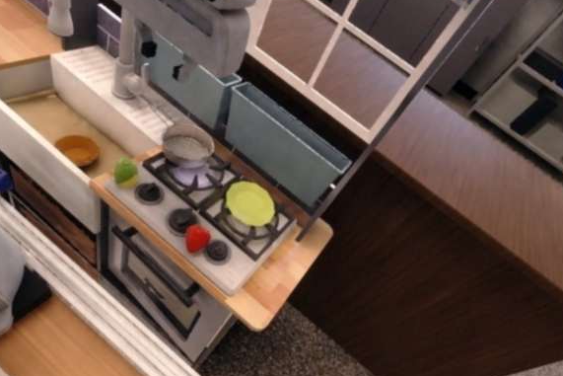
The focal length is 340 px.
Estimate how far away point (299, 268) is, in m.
0.631
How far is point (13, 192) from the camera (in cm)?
86.8
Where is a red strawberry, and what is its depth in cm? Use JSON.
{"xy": [195, 239], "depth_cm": 53.4}
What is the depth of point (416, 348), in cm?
97.0
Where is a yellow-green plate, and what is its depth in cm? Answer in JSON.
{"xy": [260, 206], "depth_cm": 64.2}
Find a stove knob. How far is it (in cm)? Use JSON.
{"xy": [178, 221], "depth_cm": 55.4}
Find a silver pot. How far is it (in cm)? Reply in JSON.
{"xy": [184, 140], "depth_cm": 67.5}
